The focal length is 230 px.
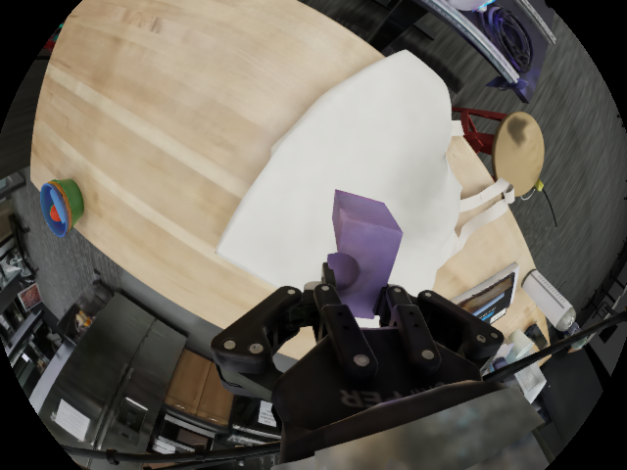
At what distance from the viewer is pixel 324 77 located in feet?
0.806

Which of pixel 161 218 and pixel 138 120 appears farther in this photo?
pixel 161 218

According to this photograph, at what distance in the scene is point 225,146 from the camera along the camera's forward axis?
28.5 centimetres

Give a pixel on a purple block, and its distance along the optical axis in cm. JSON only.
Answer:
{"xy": [363, 231], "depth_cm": 11.1}

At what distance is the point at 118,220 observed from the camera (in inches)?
12.96

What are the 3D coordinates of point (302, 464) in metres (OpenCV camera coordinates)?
(-0.002, 0.046, 0.029)

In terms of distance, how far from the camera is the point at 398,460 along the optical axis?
0.84 inches

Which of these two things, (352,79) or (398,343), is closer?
(398,343)

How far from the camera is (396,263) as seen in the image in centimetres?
26.5

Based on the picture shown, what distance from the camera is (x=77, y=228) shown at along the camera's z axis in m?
0.332

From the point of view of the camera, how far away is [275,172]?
25.5 centimetres

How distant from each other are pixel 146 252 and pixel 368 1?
159.4cm

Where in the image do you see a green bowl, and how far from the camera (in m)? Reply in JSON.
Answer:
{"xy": [72, 193], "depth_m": 0.263}

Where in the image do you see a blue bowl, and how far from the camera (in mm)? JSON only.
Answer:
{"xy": [56, 227], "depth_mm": 266}

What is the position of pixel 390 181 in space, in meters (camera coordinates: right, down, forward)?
(0.095, -0.066, 0.263)

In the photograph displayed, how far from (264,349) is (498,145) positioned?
0.890 m

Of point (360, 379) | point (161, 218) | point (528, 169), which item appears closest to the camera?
point (360, 379)

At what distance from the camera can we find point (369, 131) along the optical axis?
0.241 metres

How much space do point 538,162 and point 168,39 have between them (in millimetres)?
1195

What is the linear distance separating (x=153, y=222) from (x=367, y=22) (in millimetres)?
1433
